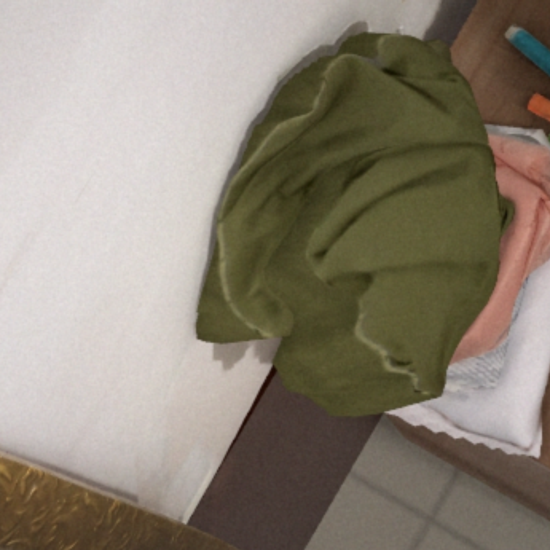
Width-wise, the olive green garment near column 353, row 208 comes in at 0.7 ft.
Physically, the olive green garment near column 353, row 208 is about 1.0 ft in length.
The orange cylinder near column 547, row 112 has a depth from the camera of 5.2 ft.
